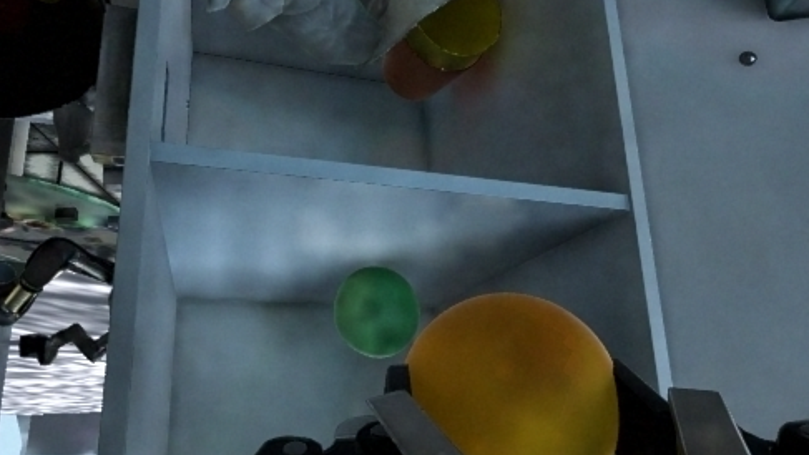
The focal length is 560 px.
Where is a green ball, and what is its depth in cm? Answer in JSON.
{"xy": [376, 321], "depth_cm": 36.4}
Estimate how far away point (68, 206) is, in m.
1.836
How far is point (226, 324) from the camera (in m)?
0.485
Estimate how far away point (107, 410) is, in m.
0.200
